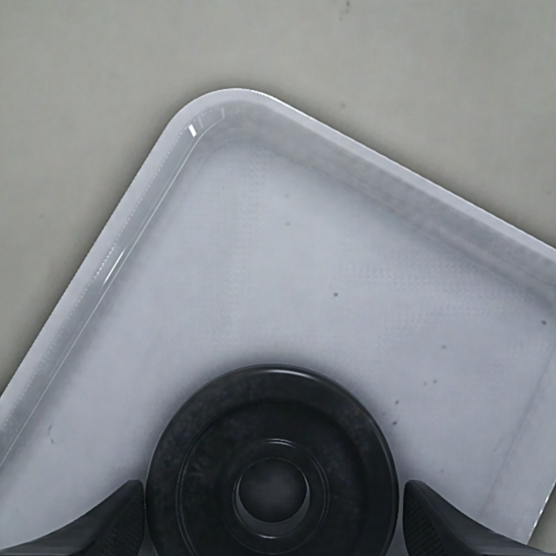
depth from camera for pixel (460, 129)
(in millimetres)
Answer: 217 mm
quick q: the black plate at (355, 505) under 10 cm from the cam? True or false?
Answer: false
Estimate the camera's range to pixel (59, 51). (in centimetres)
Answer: 21.8 cm
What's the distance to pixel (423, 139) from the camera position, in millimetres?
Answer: 217 mm
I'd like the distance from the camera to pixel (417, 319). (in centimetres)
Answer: 20.3 cm
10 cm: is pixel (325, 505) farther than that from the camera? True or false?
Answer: true
